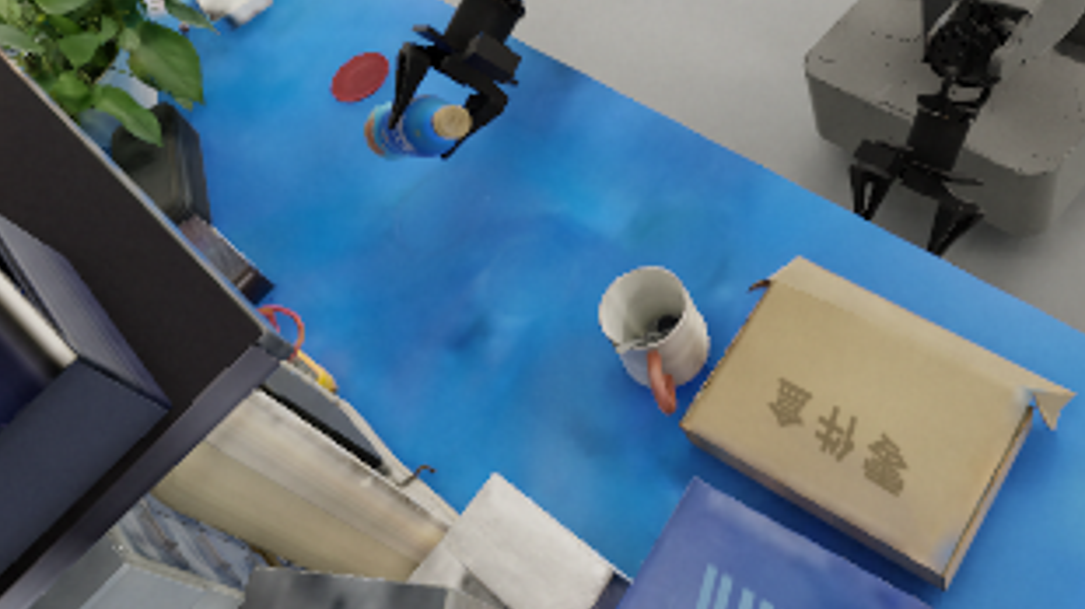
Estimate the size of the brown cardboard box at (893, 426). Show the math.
True size ≈ 23.8 cm
Edge pixels: (735, 336), (1000, 487)
Size in pixels = √((1000 − 735)² + (487 − 336)²) = 305 px
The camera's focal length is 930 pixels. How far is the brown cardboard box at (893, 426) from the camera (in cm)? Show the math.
Distance from the camera = focal length × true size / size in pixels = 930 × 23.8 / 305 = 72.6 cm
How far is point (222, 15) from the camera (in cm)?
137.5
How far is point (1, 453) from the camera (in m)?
0.391
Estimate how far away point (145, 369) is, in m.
0.457
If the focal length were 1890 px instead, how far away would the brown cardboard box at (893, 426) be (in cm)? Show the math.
Distance from the camera = focal length × true size / size in pixels = 1890 × 23.8 / 305 = 147.5 cm
